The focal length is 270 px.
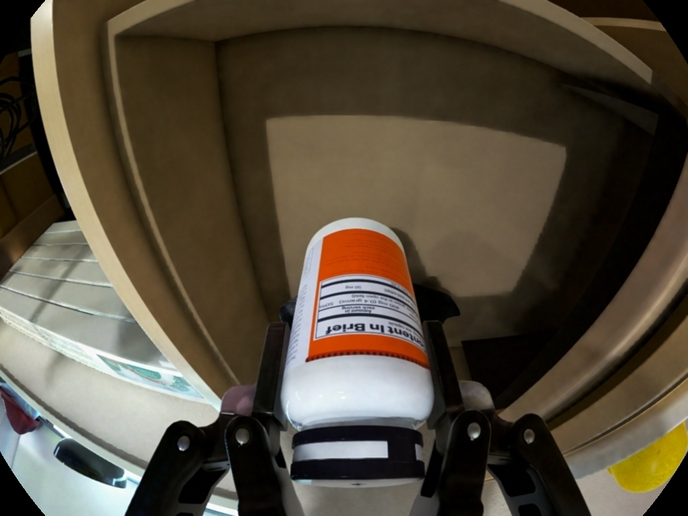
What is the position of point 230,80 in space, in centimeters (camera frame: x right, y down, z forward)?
(-7.3, -11.4, 13.9)

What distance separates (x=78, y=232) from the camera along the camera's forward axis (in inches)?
22.52

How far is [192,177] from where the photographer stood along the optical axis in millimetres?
129

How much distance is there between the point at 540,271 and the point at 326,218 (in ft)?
0.742

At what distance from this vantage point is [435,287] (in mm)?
249

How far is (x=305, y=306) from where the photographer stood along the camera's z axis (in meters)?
0.092

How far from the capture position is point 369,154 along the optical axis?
172mm

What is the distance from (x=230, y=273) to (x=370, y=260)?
5.01 inches

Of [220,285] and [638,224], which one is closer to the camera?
[638,224]

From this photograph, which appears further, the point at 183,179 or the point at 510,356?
the point at 510,356

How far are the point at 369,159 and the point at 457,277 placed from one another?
0.140 meters

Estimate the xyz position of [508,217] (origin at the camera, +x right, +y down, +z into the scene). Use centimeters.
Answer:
(13.8, -3.4, 19.8)

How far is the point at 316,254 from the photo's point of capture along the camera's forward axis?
113 millimetres

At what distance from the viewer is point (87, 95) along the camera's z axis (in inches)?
2.15

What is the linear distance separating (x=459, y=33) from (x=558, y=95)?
95 mm

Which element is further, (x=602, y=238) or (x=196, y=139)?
(x=602, y=238)

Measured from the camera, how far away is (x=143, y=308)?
0.106 meters
